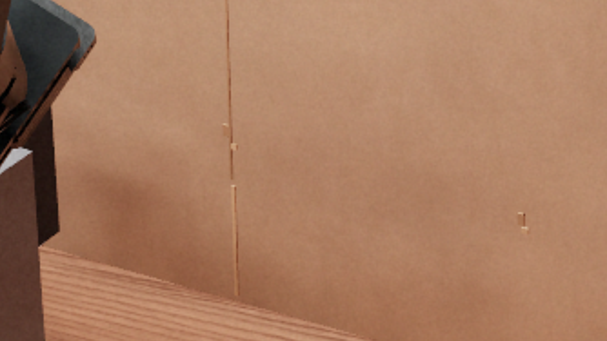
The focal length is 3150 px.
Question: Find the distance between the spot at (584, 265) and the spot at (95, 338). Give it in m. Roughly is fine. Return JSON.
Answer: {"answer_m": 0.3}

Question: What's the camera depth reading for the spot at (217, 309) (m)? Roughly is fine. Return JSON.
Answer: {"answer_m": 2.0}

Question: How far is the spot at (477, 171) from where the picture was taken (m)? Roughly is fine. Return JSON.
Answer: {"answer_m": 1.8}

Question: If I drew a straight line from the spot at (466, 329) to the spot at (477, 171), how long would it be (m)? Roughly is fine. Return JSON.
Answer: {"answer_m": 0.1}

